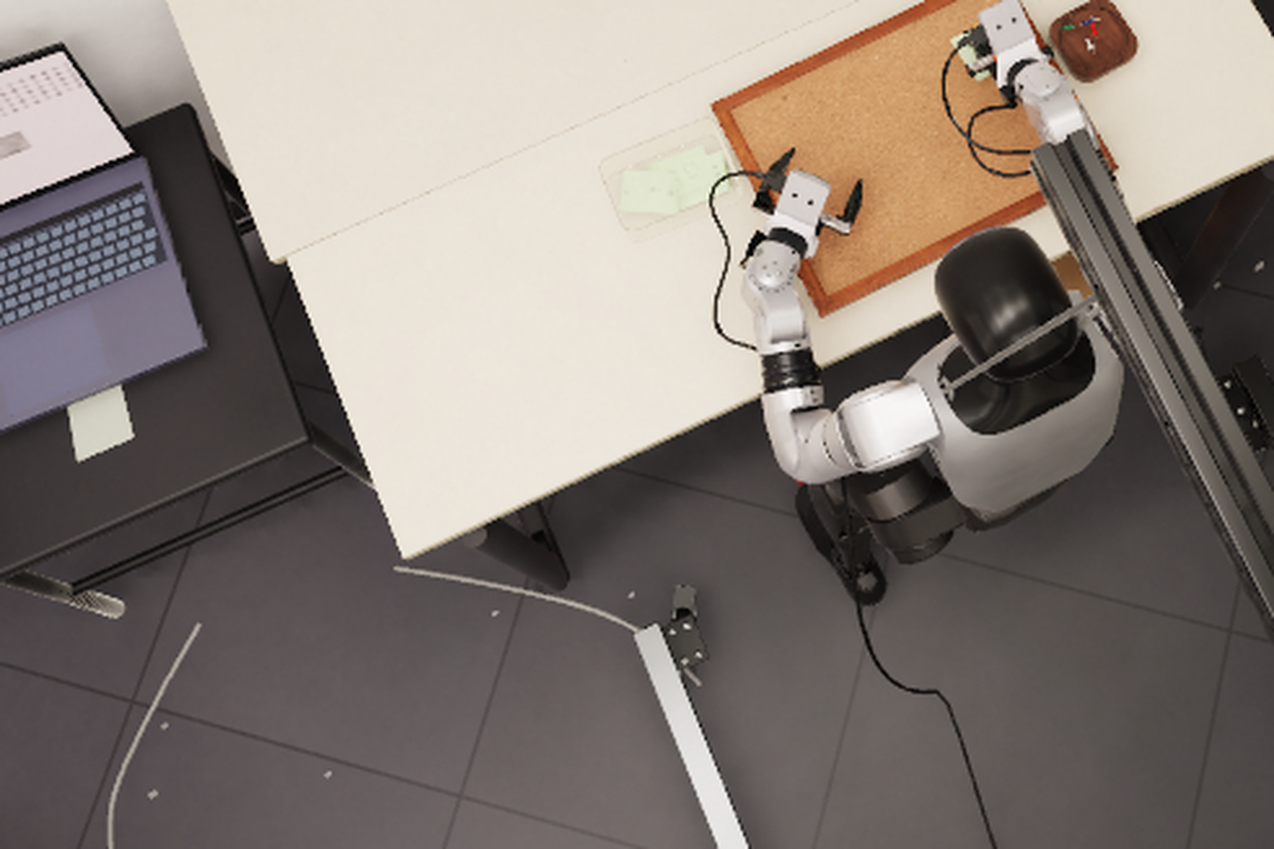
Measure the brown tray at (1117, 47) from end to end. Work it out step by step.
Actual size ≈ 9.3 cm
Edges: (1061, 57), (1126, 21)
Size in pixels = √((1126 − 1061)² + (57 − 21)²) = 74 px
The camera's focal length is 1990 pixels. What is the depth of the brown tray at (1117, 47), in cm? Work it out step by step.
Distance = focal length × actual size ÷ size in pixels = 1990 × 9.3 ÷ 74 = 250.1 cm
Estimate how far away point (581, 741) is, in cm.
293.2
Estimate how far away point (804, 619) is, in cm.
298.1
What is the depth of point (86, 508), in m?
2.462
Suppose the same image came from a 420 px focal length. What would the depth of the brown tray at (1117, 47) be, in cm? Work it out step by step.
Distance = focal length × actual size ÷ size in pixels = 420 × 9.3 ÷ 74 = 52.8 cm
